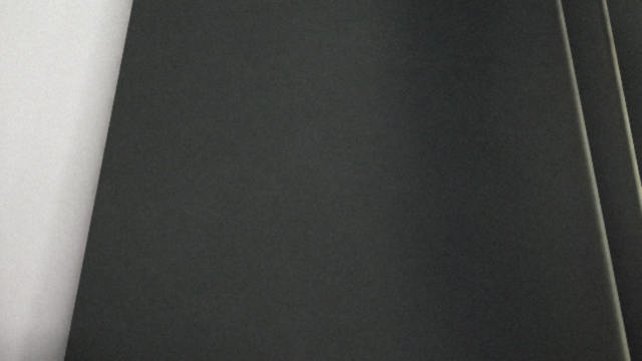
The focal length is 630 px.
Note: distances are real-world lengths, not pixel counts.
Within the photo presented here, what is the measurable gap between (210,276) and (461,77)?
0.063 meters

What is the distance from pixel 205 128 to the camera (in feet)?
0.406

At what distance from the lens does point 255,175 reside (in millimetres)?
119

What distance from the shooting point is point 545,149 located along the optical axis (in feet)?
0.390

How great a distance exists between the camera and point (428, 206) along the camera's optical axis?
0.115 meters

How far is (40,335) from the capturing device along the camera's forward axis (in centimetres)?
11.7

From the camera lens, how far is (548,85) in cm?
12.5

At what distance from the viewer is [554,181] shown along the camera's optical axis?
116 mm

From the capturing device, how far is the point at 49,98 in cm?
13.3

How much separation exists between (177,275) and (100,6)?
0.239 feet

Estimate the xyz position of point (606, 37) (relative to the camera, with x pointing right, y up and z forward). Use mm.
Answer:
(67, 33, 147)

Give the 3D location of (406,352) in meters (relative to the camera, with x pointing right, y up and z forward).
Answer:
(0.014, -0.028, 0.104)

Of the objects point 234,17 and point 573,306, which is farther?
point 234,17

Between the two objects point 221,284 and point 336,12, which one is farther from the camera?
point 336,12

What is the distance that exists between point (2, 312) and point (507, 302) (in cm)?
8.9

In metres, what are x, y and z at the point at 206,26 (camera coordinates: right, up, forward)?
(-0.025, 0.033, 0.135)

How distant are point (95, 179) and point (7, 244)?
0.072ft

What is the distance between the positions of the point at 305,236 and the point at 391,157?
2.3 cm

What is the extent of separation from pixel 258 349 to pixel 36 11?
8.9cm

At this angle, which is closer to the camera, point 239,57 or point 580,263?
point 580,263

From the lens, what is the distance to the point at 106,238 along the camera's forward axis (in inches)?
4.50
